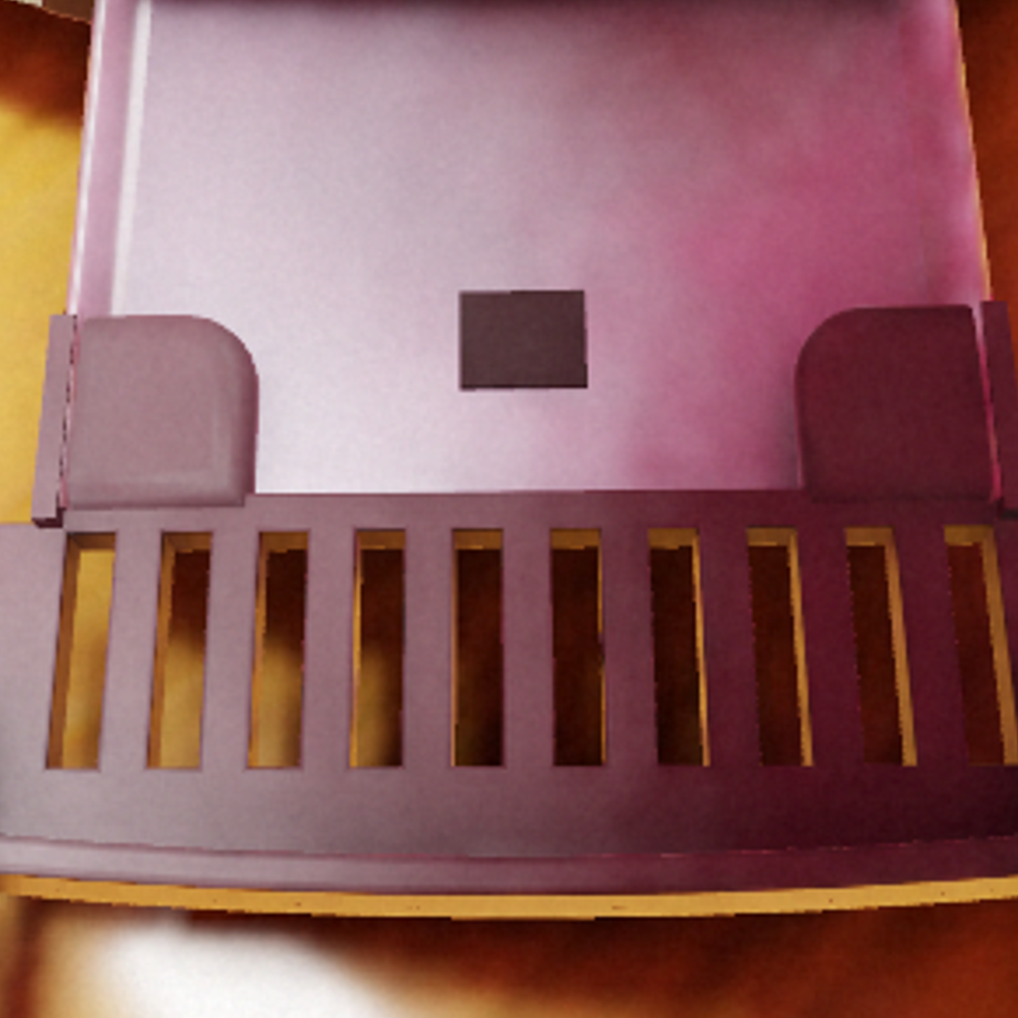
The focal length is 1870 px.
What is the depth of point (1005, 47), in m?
0.154
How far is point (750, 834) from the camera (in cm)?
10.8
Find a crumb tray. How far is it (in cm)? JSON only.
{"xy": [662, 190], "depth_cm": 12.8}
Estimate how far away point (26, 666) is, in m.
0.114
